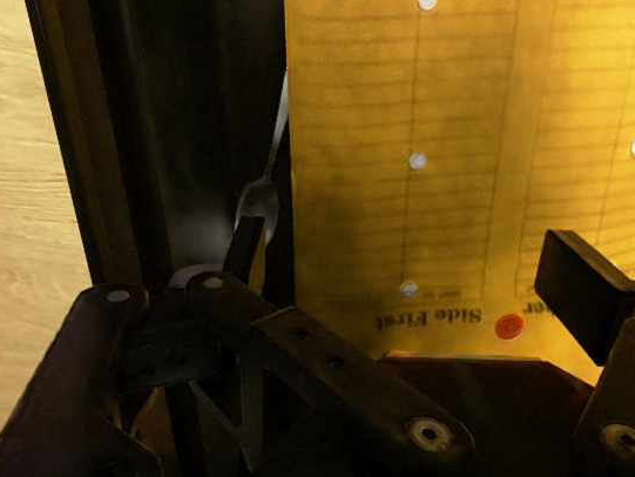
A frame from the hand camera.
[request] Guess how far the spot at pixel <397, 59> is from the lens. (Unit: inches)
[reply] 9.2 inches
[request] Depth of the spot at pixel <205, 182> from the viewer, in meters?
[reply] 0.292 meters
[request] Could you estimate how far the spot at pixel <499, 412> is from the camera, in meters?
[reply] 0.083 meters
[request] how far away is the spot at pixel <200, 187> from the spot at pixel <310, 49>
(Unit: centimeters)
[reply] 9.7 centimeters
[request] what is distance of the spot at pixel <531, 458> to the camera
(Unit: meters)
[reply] 0.074 meters
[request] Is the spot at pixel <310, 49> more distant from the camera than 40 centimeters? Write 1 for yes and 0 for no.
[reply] 0
